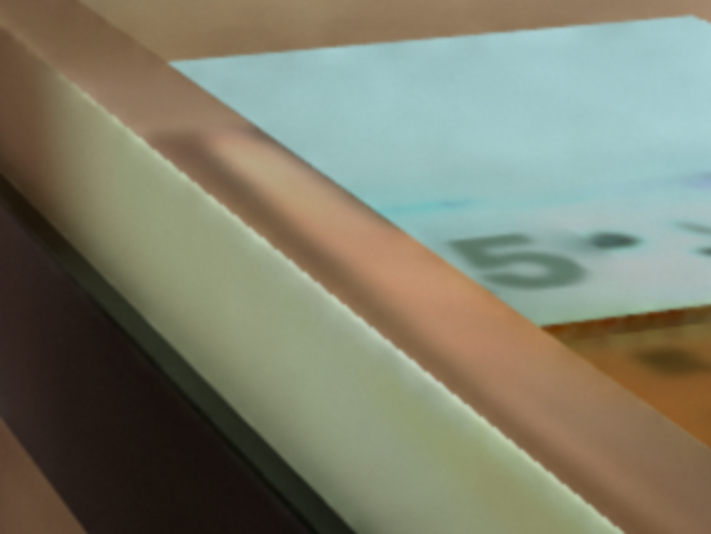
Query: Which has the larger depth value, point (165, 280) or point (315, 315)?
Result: Point (165, 280).
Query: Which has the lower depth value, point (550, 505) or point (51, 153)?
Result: Point (550, 505).
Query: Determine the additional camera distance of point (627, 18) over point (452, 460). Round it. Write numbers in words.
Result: Twenty-three centimetres.
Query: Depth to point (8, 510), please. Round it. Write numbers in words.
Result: Thirty-eight centimetres.
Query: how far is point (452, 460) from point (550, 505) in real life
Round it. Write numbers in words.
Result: Two centimetres.
